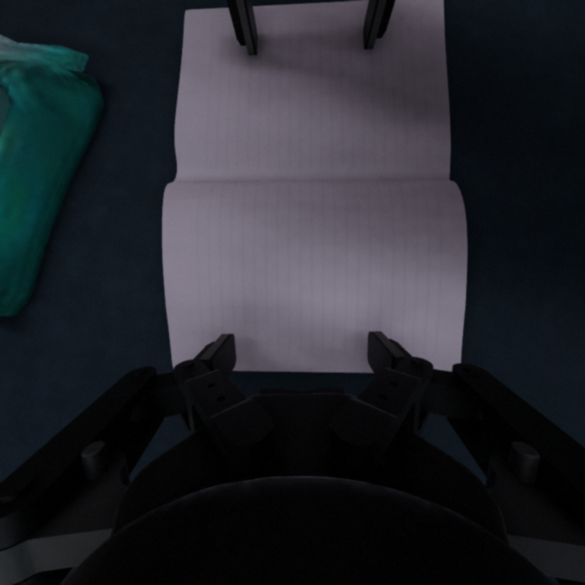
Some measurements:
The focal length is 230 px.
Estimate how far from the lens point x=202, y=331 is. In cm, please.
16.6 centimeters, roughly.
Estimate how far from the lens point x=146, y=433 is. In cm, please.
8.9 centimeters, roughly.
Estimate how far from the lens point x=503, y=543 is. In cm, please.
2.5 centimeters, roughly.
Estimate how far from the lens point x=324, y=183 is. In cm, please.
16.6 centimeters, roughly.
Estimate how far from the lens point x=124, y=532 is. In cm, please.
2.6 centimeters, roughly.
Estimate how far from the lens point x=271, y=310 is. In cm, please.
16.1 centimeters, roughly.
